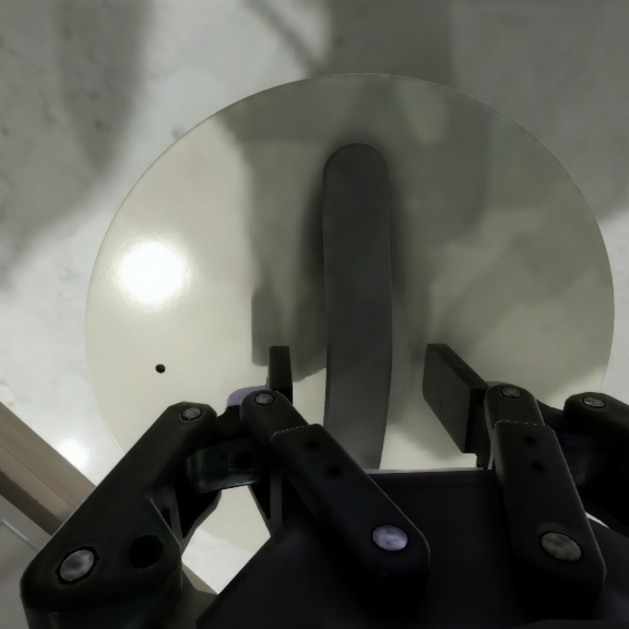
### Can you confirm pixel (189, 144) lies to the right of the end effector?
no

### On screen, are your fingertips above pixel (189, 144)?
no

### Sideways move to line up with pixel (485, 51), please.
8.4 cm right

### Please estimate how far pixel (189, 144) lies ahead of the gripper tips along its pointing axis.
~0.7 cm

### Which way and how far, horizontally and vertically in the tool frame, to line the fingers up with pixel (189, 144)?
5.9 cm left, 7.8 cm up

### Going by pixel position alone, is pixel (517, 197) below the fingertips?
no

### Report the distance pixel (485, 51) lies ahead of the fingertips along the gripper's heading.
~12.3 cm

